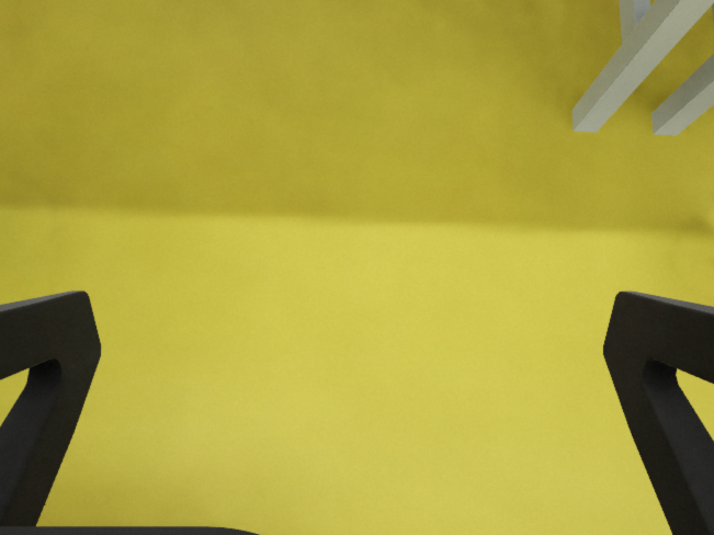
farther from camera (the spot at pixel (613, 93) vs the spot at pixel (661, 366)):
the spot at pixel (613, 93)
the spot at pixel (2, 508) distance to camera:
8.1 centimeters
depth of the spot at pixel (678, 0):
65.3 centimeters
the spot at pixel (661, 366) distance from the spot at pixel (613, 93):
85.1 centimeters
